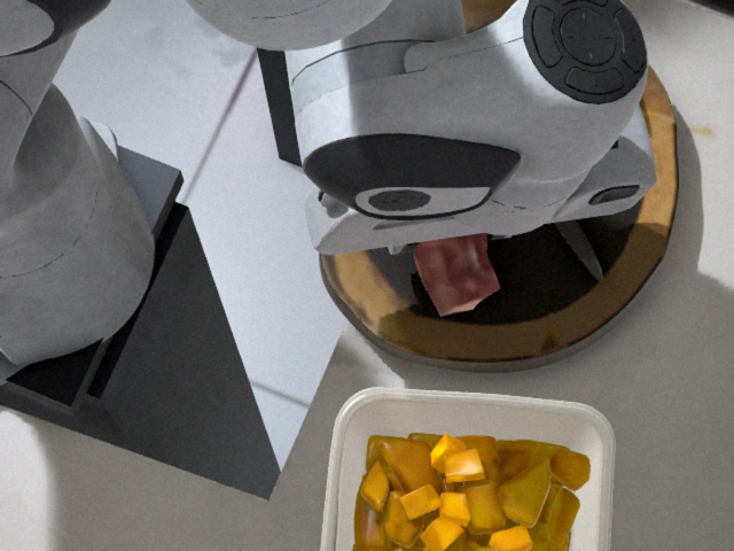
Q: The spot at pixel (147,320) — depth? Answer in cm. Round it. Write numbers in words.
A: One hundred forty-nine centimetres
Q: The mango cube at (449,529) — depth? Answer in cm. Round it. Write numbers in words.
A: One hundred thirty-five centimetres
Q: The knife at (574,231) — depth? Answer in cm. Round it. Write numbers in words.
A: One hundred forty-two centimetres
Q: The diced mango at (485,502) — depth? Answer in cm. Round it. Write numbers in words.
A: One hundred thirty-six centimetres
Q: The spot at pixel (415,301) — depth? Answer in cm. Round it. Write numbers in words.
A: One hundred forty-two centimetres
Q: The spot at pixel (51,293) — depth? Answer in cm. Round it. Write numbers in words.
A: One hundred thirty-five centimetres
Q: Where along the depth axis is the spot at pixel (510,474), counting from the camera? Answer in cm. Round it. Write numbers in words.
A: One hundred thirty-seven centimetres
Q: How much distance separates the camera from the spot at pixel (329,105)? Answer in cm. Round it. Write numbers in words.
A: One hundred fourteen centimetres
